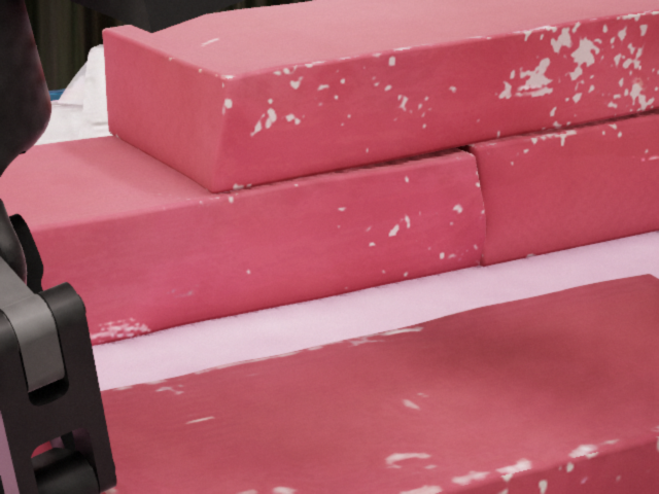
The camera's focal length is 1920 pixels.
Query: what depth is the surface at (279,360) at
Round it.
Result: It's roughly 0.60 m from the lens.
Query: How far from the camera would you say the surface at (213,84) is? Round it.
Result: Approximately 0.77 m.
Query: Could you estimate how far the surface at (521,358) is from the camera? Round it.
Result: 0.60 m from the camera.
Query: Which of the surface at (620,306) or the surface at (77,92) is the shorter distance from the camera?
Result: The surface at (620,306).
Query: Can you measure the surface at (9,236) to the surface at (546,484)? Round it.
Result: Somewhere around 0.17 m.
